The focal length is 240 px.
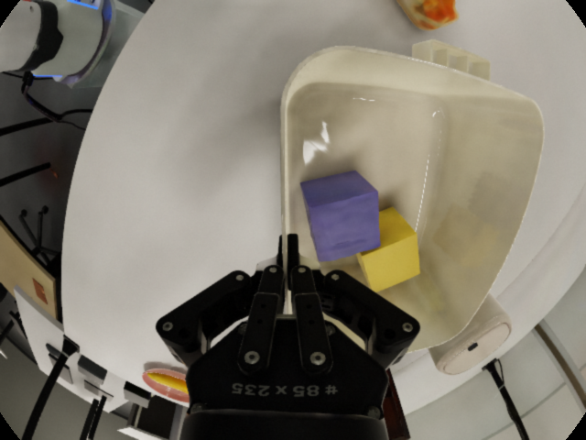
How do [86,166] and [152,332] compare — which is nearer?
[86,166]

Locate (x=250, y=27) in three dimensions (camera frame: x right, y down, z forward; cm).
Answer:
(-4.2, -19.1, 18.3)

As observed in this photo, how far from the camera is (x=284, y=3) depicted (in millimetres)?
172

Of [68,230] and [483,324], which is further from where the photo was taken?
[68,230]

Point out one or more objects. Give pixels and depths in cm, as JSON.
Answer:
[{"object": "yellow block", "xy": [385, 273], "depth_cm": 23.5}, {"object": "purple cube", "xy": [329, 207], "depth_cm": 19.6}]

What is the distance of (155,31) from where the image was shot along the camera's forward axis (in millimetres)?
173

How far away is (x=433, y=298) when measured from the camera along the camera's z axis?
0.811 ft

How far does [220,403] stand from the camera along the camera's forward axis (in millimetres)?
68

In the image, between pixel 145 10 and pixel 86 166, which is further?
pixel 145 10

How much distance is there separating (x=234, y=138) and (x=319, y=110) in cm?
9.2

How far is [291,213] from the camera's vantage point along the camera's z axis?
256 mm

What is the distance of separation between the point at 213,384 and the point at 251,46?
263 millimetres

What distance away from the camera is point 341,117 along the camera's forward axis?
0.712ft

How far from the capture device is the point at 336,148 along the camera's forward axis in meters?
0.232

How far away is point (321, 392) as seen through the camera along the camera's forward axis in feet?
0.240

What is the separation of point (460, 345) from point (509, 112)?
0.278 metres

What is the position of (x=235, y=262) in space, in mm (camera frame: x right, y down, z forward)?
(-76, 57, 313)

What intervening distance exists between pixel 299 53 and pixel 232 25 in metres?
0.076
